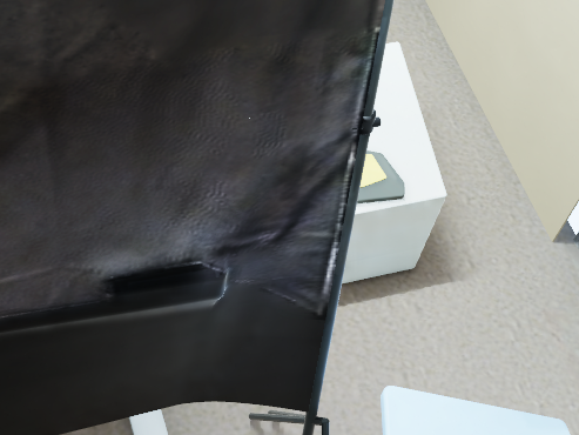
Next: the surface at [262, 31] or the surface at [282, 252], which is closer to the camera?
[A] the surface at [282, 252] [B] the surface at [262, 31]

B

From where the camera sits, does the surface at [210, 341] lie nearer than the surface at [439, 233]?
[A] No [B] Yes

B

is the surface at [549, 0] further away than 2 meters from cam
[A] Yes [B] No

A

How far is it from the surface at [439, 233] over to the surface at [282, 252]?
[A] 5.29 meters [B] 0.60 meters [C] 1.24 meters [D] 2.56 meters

C

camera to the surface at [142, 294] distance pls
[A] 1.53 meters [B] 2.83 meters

A

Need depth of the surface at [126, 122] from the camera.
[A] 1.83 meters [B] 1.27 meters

B

